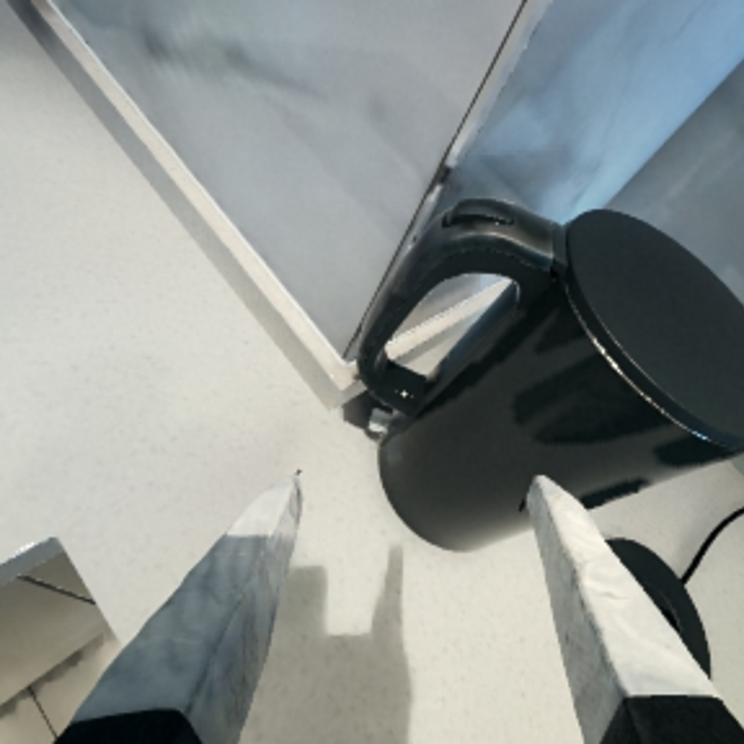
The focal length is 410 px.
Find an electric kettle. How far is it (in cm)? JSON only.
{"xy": [577, 375], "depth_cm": 16.4}
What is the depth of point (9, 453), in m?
0.238
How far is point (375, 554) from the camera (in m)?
0.295
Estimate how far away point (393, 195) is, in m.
0.215
